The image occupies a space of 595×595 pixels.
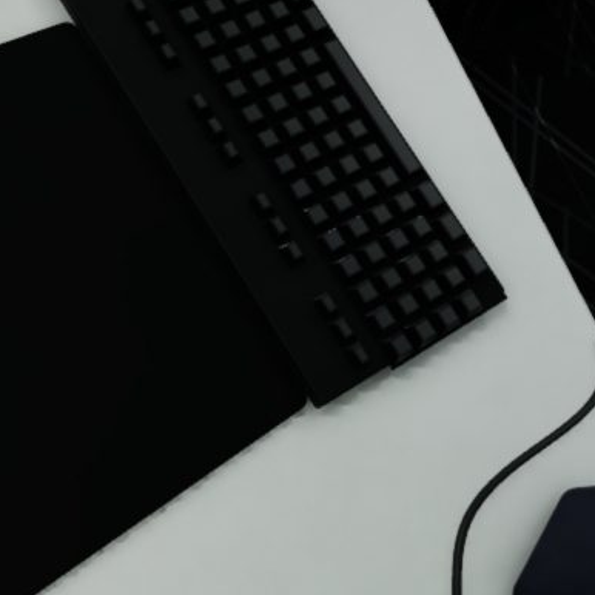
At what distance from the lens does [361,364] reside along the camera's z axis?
0.408 meters

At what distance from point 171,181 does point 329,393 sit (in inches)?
6.60

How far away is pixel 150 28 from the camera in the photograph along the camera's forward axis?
447mm

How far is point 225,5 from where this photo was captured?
477mm

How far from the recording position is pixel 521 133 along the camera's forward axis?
154.3 centimetres

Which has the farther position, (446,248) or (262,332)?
(446,248)

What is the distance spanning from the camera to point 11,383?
36.9 centimetres

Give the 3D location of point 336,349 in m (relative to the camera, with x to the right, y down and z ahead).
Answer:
(0.024, 0.033, 0.416)

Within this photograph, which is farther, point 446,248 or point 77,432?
point 446,248

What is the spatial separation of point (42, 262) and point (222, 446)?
15.2cm

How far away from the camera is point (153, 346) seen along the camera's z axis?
397 mm

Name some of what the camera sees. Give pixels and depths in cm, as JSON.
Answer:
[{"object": "black keyboard", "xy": [202, 74], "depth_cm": 45.5}, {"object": "flat black rectangle", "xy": [63, 372], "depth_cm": 37.8}]

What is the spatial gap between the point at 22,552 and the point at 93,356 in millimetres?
115

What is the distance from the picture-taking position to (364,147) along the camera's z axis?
0.468 metres

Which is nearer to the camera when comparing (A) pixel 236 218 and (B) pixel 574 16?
(A) pixel 236 218

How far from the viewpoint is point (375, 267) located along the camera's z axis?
0.439m

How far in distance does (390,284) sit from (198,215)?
0.129m

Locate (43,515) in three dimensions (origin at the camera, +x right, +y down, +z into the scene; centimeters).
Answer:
(-13.9, 11.9, 35.0)
